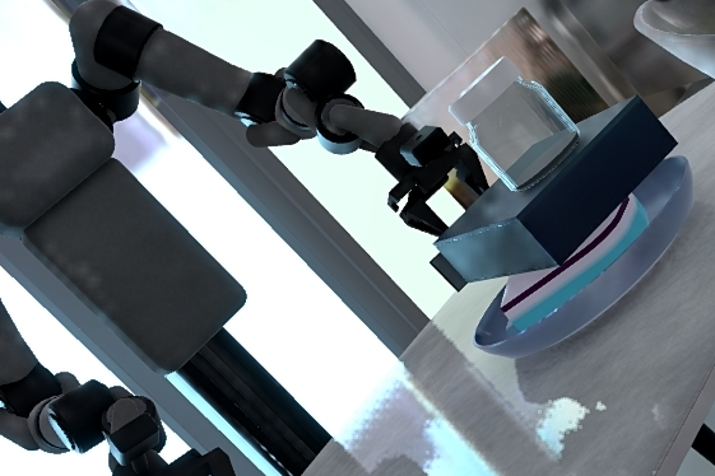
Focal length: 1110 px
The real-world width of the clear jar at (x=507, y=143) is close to 7.8 cm.
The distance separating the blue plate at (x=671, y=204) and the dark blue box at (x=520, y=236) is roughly 12.5 cm.
